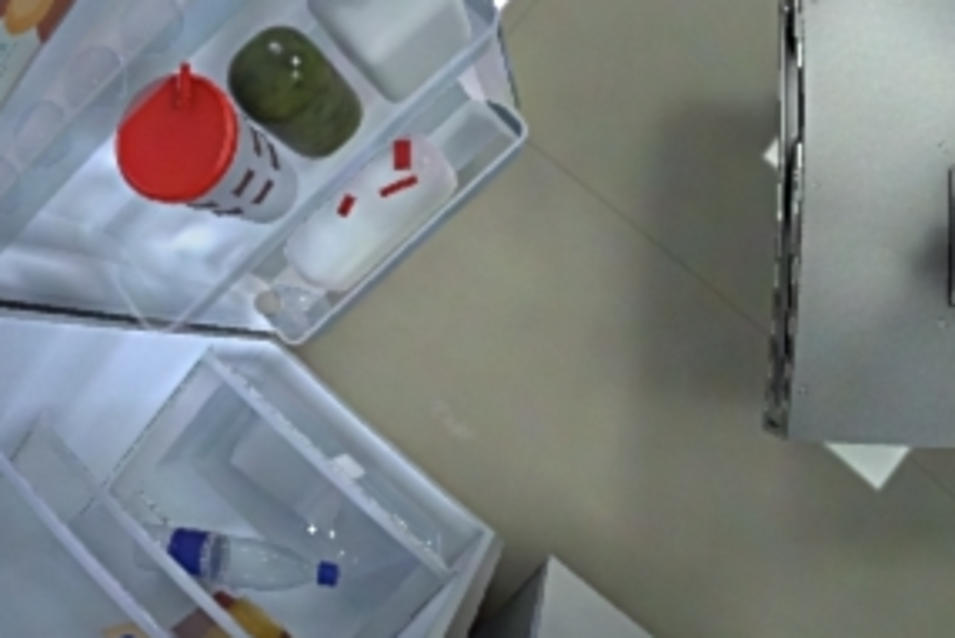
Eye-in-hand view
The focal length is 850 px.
<question>how far away is the dark green rounded cylinder from the camera in this shot
Answer in a sentence.</question>
<answer>The depth is 62.8 centimeters.</answer>
<question>What's the dark green rounded cylinder's width? Tell me briefly.</question>
<answer>About 7.2 centimeters across.</answer>
